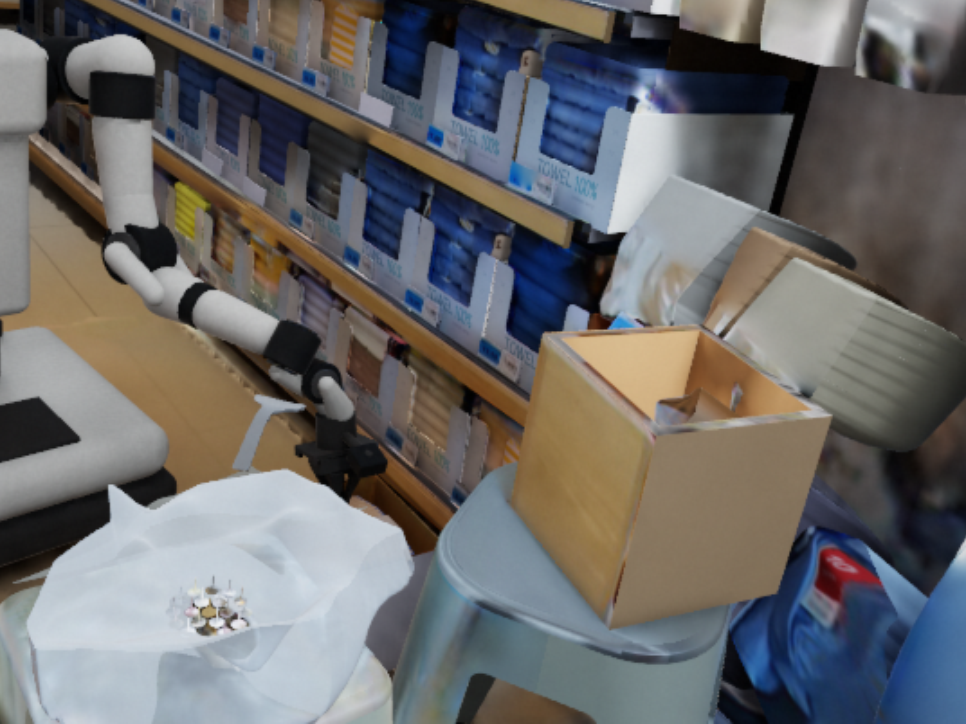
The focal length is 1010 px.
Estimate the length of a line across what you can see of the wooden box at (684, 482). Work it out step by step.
Actual size ≈ 28.1 cm
Edges: (520, 451), (805, 505)
Size in the image = √((805 - 520)² + (505 - 451)²) = 290 px
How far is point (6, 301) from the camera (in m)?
1.478
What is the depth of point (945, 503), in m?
1.384
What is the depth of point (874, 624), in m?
1.114
